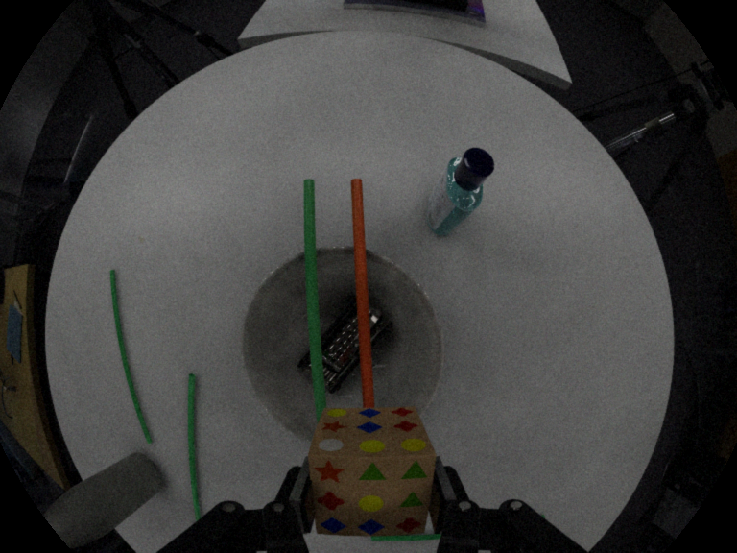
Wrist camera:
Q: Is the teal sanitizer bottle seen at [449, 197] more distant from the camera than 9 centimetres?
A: Yes.
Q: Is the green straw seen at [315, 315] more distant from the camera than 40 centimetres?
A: No.
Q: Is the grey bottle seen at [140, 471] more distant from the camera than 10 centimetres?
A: Yes.
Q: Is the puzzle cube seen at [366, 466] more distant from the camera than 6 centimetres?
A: Yes.
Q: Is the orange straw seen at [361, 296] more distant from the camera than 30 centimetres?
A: No.
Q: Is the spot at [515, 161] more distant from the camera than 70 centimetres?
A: No.
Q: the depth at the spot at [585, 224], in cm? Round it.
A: Roughly 28 centimetres from the viewpoint.
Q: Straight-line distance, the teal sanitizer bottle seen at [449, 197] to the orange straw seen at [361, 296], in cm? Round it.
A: approx 10 centimetres
